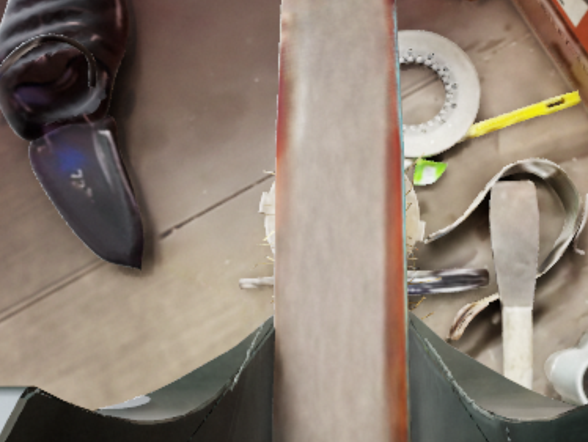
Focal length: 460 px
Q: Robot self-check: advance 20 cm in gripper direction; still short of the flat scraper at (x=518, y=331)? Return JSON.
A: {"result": false}
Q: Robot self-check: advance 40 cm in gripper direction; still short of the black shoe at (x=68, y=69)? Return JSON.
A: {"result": false}
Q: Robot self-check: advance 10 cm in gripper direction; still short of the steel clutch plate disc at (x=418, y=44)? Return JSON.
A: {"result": true}
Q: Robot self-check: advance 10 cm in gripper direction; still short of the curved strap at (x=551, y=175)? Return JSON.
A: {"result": true}
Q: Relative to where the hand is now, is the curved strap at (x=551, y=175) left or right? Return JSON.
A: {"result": "right"}
